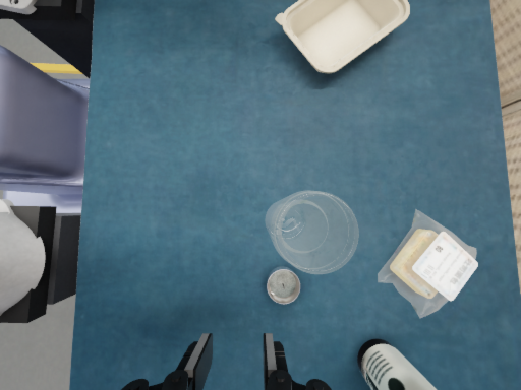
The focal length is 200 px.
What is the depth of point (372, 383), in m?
0.267
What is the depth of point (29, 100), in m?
0.368
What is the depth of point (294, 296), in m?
0.303
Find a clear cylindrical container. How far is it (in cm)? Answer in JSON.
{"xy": [302, 232], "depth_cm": 30.1}
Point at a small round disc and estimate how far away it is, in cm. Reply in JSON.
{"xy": [282, 276], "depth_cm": 31.3}
